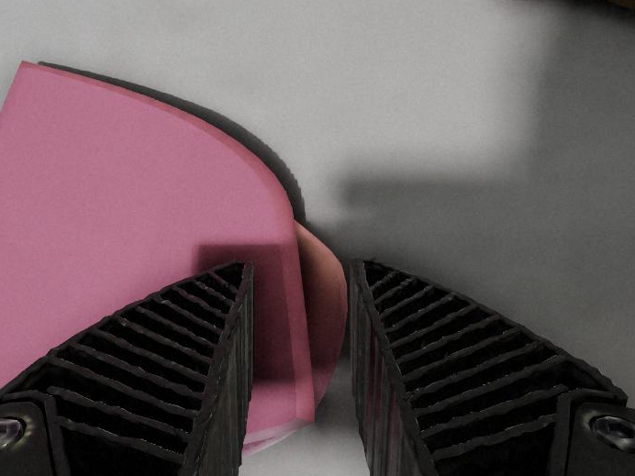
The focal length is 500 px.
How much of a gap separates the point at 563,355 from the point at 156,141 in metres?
0.083

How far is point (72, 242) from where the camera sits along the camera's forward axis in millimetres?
103

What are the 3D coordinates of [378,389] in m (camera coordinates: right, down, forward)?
(0.008, 0.021, 0.069)

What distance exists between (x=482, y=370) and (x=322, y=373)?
5.1cm

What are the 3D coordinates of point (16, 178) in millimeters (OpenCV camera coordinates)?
(-65, -13, 105)

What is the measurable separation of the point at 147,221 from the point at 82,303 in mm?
21

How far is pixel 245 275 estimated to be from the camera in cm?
8.8

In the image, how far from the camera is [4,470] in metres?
0.046

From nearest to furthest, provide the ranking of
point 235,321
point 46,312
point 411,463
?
point 411,463
point 235,321
point 46,312

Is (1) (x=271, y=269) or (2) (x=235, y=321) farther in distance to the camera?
(1) (x=271, y=269)

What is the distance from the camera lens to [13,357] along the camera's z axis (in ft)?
0.334

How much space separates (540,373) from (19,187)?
0.104m

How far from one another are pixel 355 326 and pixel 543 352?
3.1 centimetres

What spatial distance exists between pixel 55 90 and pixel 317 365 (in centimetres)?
8.2

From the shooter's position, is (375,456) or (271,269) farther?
(271,269)

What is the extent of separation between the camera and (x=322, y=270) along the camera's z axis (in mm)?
110

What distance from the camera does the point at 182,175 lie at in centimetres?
10.3

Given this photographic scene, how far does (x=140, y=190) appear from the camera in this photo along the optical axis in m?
0.103

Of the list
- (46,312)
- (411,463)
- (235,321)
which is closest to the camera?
(411,463)

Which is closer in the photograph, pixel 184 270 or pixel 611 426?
pixel 611 426

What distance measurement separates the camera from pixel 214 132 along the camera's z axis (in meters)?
0.105

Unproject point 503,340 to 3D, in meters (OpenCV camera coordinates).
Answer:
(0.025, 0.014, 0.070)

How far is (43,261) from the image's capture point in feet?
0.337
